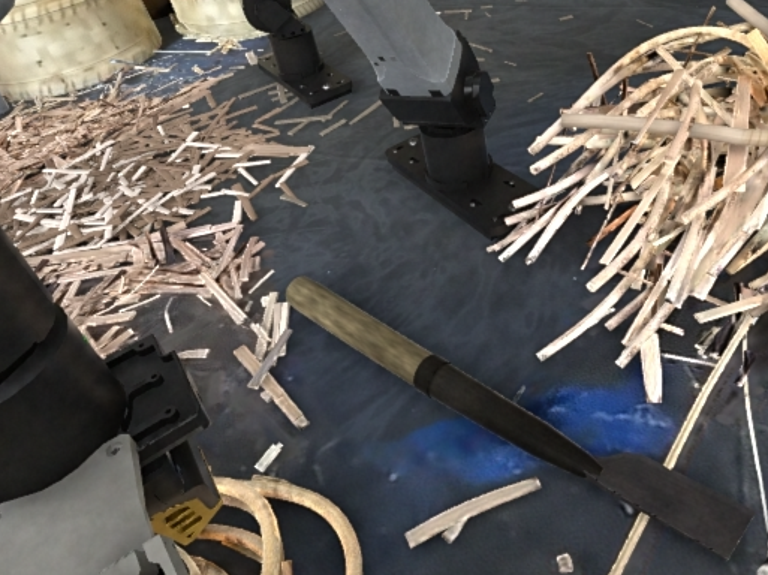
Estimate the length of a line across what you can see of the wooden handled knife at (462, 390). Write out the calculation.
Physical size ≈ 35.4 cm
Opposite edges: (286, 298), (740, 535)
Size in the image = √((740 − 286)² + (535 − 298)²) = 512 px
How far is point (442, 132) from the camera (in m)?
0.59
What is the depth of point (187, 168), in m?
0.74
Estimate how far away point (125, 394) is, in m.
0.25
